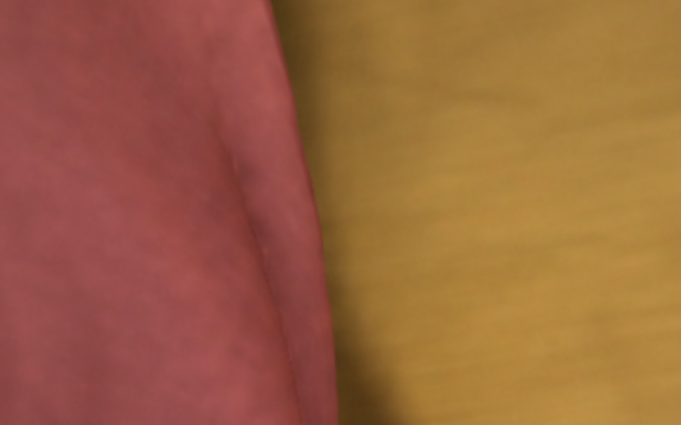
Depth ordering question: point (68, 205) in front of point (491, 264) relative to the camera?
yep
Depth ordering question: point (392, 36) in front of point (42, 204) relative to the camera?
nope
Would you say point (140, 143) lies more than 20 cm from where the camera is?
nope
What depth would a depth sensor at the camera report for point (292, 294)?
10.5 cm
Give me the depth of point (102, 134).
9.0 cm
